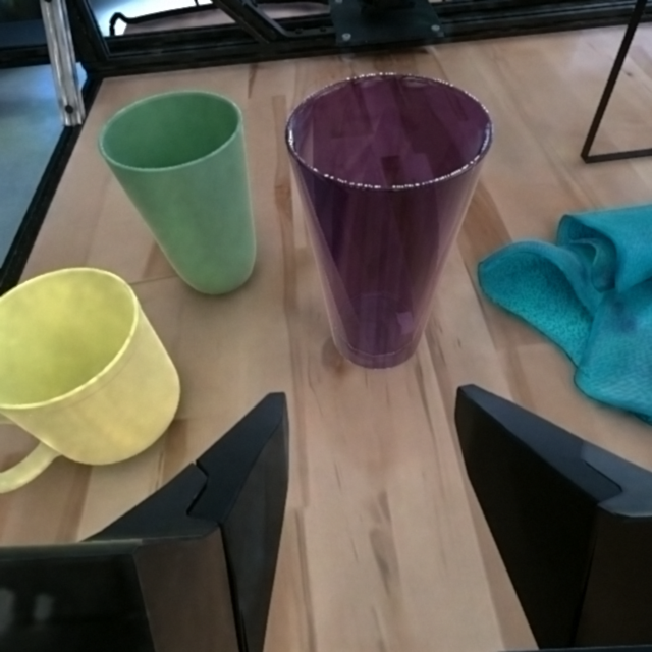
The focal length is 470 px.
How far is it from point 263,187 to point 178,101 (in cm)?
13.8

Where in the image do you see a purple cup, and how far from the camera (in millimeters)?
(381, 142), 253 millimeters

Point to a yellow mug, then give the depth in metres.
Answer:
(115, 393), 0.229 metres

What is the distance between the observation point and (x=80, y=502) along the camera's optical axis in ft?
0.896

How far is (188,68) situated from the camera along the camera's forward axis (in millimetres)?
580

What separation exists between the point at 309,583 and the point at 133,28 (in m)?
0.751

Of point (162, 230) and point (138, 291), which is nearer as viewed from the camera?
point (162, 230)

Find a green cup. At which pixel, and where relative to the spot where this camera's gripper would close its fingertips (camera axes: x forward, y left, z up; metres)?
(169, 137), offset (0.207, 0.117, 0.149)

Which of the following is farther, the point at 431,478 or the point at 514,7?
the point at 514,7

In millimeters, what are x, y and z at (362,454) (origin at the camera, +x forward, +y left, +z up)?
(280, -22, -77)

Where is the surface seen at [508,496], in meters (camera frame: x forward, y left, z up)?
(0.082, -0.032, -0.030)

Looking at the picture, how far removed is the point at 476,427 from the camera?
9.6 centimetres

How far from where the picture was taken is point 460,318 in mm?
335

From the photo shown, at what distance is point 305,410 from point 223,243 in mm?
122

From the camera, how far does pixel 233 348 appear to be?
13.03 inches

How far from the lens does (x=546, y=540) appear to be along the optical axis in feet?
0.235

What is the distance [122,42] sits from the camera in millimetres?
597

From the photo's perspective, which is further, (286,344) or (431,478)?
(286,344)

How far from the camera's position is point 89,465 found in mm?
286

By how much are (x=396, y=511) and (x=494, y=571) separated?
0.056 meters
